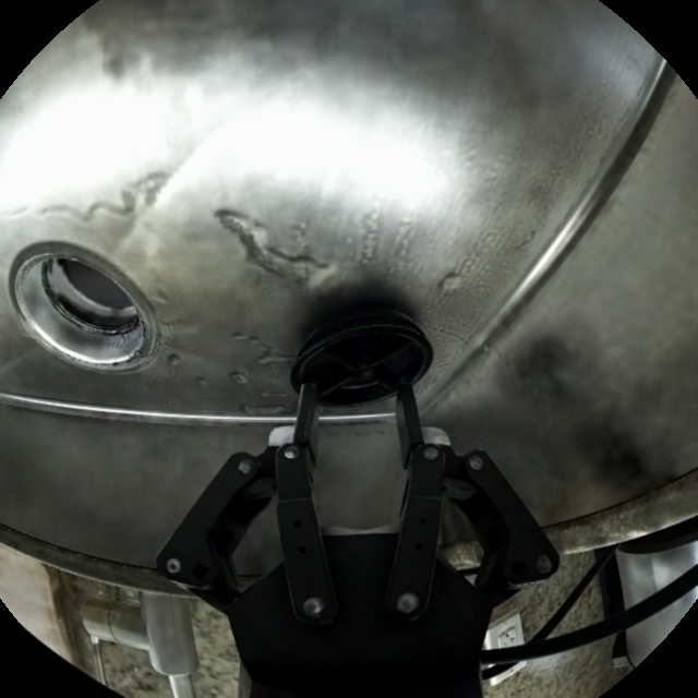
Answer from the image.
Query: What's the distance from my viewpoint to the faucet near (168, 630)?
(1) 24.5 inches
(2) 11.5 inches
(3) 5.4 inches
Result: 3
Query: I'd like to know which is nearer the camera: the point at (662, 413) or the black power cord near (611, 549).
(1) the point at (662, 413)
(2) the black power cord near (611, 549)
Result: 1
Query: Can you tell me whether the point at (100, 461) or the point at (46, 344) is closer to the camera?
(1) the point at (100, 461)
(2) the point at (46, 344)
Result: 2
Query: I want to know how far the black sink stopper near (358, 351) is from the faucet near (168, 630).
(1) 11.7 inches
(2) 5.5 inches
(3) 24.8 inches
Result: 1
